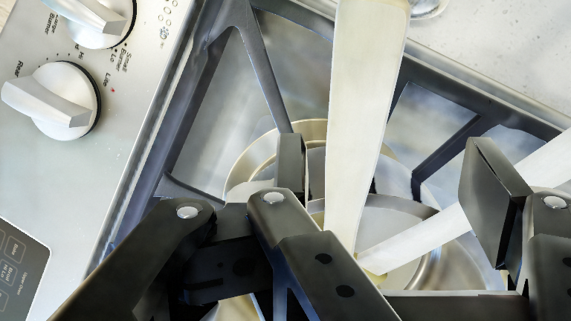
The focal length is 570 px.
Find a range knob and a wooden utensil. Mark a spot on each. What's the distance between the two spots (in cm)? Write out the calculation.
Range knob: pixel (65, 88), depth ≈ 36.7 cm
Wooden utensil: pixel (381, 50), depth ≈ 19.6 cm
Difference across the image ≈ 17.7 cm
Depth difference = 36.7 − 19.6 = 17.1 cm
Straight-line distance = √(difference across the image² + depth difference²) = √(17.7² + 17.1²) = 24.6 cm
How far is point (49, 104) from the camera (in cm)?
35.3
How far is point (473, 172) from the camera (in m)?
0.16
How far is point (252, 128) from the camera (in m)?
0.45
